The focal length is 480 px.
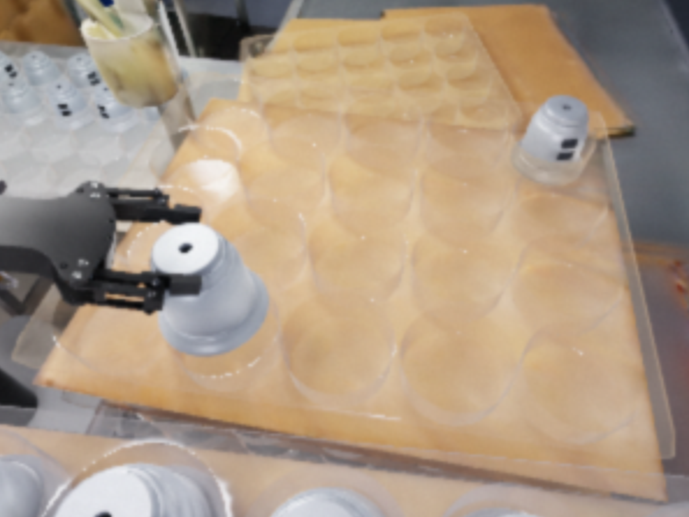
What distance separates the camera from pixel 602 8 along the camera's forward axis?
1.36 m

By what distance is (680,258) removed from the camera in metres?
0.82

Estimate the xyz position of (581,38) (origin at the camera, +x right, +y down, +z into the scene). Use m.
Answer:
(0.643, -0.588, 1.269)

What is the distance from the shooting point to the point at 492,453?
15.89 inches

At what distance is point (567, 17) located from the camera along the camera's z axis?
4.388ft

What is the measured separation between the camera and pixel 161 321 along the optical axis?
1.320ft

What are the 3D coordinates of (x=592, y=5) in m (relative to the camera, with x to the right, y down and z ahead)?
(0.729, -0.730, 1.373)

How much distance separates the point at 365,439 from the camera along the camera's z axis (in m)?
0.42

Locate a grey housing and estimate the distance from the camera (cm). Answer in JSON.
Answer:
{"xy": [240, 304], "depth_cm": 38.0}

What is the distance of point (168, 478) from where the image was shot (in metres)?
0.27

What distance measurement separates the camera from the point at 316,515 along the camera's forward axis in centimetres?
23.4
